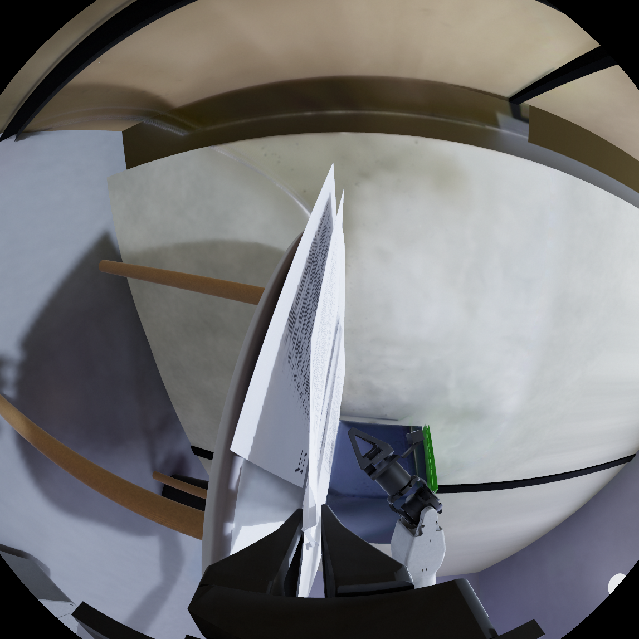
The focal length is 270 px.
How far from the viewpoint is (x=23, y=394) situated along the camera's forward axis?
1.212 feet

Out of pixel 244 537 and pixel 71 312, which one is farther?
pixel 71 312

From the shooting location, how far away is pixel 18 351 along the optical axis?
368 millimetres

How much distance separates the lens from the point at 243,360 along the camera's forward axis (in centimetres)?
15.4

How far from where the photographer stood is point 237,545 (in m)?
0.107

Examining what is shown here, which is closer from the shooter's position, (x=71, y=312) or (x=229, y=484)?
(x=229, y=484)

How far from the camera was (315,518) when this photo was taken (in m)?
0.103

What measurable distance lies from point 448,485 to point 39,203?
173.0 centimetres

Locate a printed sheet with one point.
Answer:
[318, 347]

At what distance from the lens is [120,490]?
231 millimetres

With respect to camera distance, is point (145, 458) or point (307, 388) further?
point (145, 458)

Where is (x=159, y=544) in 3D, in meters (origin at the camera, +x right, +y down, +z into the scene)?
(-0.739, 1.025, 0.790)

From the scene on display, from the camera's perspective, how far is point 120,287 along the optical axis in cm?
73.1

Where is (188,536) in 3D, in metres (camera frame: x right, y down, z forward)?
(-0.711, 1.166, 1.015)

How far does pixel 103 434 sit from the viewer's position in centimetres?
64.1

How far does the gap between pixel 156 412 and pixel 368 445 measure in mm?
834

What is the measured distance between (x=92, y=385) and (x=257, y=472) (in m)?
0.831

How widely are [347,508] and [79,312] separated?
3.036 ft
